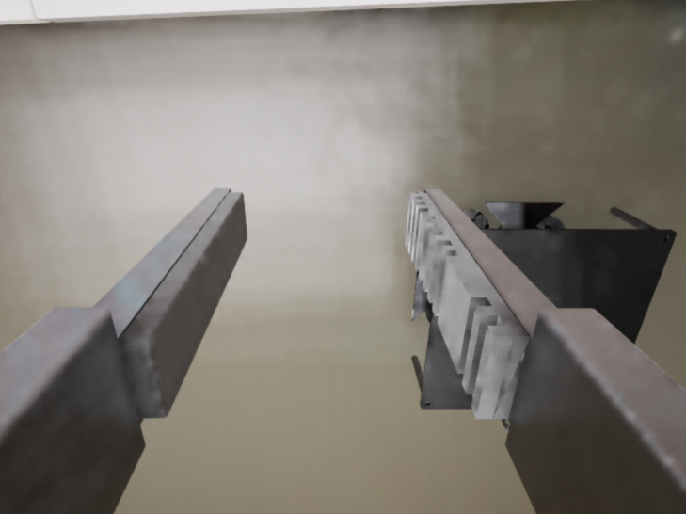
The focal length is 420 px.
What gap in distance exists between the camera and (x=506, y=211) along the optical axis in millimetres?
1061

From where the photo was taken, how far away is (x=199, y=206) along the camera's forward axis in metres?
0.081

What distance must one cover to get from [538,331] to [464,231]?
0.031m

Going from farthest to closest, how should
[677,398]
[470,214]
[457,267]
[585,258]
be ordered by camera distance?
[470,214] → [585,258] → [457,267] → [677,398]

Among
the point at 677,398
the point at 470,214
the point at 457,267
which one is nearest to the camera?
the point at 677,398

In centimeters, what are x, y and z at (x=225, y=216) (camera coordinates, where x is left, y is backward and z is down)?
(2.2, -7.7, -0.7)

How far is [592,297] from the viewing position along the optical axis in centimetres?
96.1

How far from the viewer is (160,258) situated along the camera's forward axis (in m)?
0.060

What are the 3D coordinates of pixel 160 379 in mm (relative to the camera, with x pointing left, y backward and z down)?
(21, -47, 14)

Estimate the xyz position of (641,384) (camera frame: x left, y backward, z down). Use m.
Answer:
(-0.023, -0.033, 0.010)

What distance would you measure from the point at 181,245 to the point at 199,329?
1.4cm

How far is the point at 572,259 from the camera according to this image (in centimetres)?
91.8

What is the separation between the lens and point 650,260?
925mm

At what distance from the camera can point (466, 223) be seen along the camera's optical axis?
0.075 meters

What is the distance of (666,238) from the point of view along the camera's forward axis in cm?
90.9

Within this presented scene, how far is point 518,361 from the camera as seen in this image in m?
0.045

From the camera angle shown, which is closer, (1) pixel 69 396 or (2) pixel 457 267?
(1) pixel 69 396

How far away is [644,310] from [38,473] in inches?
47.08

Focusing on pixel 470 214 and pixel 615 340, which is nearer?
pixel 615 340

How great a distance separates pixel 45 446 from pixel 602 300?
1.122 m
